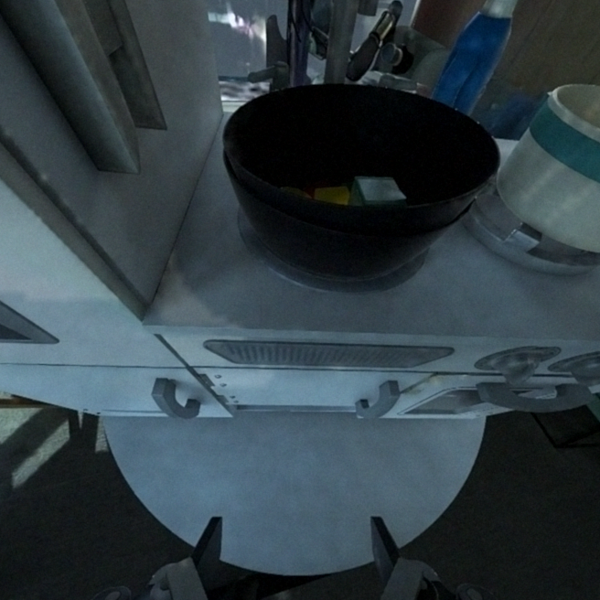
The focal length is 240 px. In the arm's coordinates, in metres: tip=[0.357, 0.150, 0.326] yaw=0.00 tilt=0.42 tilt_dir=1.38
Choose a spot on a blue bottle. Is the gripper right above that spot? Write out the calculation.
Blue bottle: pixel (462, 62)
Spot straight below the gripper: (283, 477)
Gap right in the image ≈ 0.139 m
Gap up in the image ≈ 0.341 m
Image right, in the arm's axes = (cos(yaw), sin(yaw)) = (cos(0.00), sin(0.00)) = (1.000, 0.000)
Image up, in the arm's axes = (-sin(yaw), cos(yaw)) = (0.000, 1.000)
Move = gap right × image right + gap up × image up = 0.139 × (1.000, 0.000) + 0.341 × (0.000, 1.000) = (0.139, 0.341) m
Goal = tip + move = (0.357, 0.150) + (0.139, 0.341) = (0.496, 0.491) m
Distance to move = √(0.139² + 0.341²) = 0.368 m
Lined up (within 0.02 m)? 0.368 ≥ 0.02, so no
